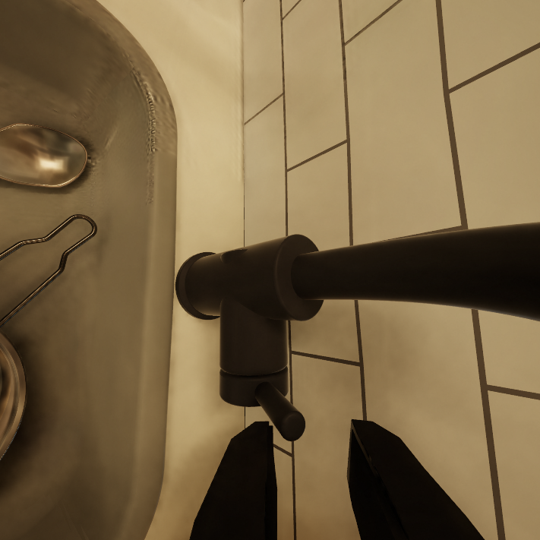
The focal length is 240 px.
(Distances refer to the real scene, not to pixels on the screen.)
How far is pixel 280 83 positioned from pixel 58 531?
0.820 feet

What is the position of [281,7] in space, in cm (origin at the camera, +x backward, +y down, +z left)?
(-14.6, -16.2, -0.7)

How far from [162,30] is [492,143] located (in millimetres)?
164

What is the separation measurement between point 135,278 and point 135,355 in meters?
0.035

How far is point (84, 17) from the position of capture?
98mm

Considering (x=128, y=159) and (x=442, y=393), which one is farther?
(x=128, y=159)

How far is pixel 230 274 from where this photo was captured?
3.59 inches

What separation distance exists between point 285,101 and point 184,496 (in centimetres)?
21.3

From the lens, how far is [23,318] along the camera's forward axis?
0.126m

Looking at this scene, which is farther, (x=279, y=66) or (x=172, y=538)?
(x=279, y=66)

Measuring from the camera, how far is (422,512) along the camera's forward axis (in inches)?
1.76

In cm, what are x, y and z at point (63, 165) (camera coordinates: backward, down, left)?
(-14.0, -6.1, 12.2)

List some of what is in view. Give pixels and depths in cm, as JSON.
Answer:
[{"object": "silver pot", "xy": [7, 415], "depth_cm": 10.5}]

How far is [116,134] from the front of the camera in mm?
136

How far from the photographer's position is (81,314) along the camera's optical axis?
13.8 centimetres

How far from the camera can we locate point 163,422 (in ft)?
0.340

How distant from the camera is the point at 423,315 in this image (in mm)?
82
